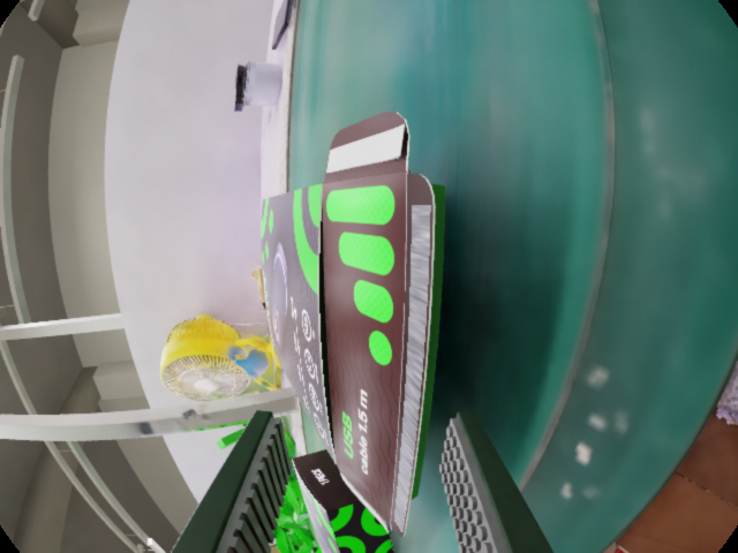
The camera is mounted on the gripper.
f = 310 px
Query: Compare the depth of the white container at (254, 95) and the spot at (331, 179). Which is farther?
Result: the white container at (254, 95)
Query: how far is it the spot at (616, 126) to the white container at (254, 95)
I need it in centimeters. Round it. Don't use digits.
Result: fifty-one centimetres
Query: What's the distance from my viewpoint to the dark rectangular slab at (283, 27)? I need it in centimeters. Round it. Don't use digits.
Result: thirty-six centimetres
